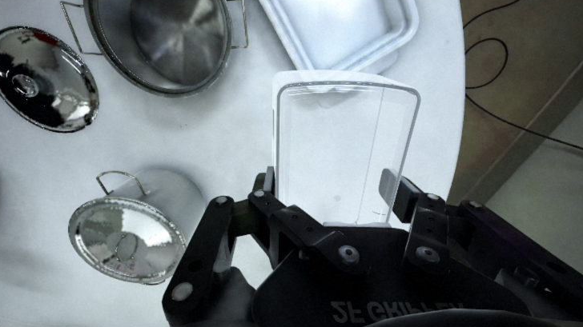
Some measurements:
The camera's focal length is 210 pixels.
Operator: In this image, how far are the gripper's fingertips from the silver pot seen at x=162, y=33 in centimetres?
Robot: about 18.4 cm
Operator: Give the straight-line distance between the lid seen at x=43, y=81 and the tool tip. Give it in centimetres.
Robot: about 26.1 cm
